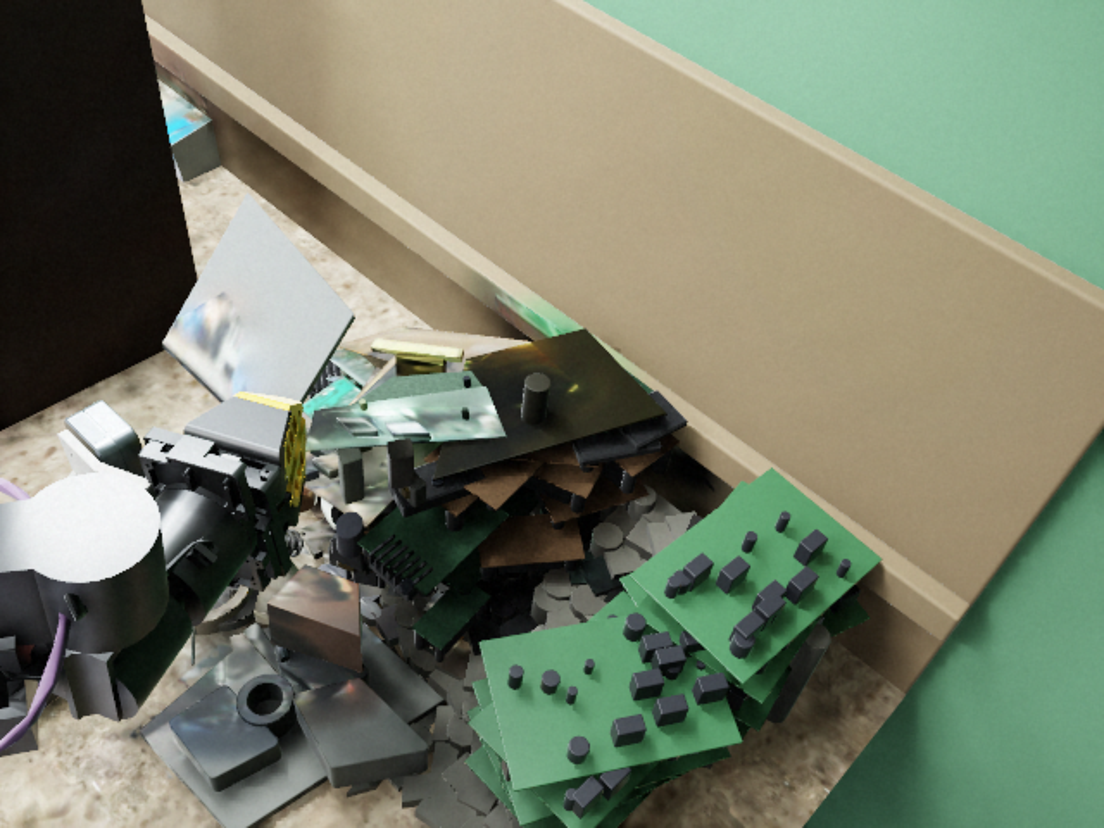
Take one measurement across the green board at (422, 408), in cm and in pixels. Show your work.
Physical size ≈ 14.0 cm
Edge pixels: (312, 416), (493, 403)
Size in pixels = √((493 - 312)² + (416 - 403)²) = 181 px
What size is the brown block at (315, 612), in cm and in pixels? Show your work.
Physical size ≈ 7.1 cm
Edge pixels: (270, 598), (362, 628)
Size in pixels = √((362 - 270)² + (628 - 598)²) = 97 px
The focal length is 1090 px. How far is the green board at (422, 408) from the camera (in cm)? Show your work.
Distance from the camera = focal length · physical size / size in pixels = 1090 · 14.0 / 181 = 84.3 cm
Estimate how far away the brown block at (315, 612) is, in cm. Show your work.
Distance from the camera = focal length · physical size / size in pixels = 1090 · 7.1 / 97 = 79.8 cm
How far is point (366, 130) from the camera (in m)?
1.028
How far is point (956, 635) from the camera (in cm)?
85.9
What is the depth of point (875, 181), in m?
0.669
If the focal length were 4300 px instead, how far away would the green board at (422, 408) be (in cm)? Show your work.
Distance from the camera = focal length · physical size / size in pixels = 4300 · 14.0 / 181 = 332.6 cm
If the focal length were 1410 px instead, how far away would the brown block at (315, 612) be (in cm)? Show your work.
Distance from the camera = focal length · physical size / size in pixels = 1410 · 7.1 / 97 = 103.2 cm
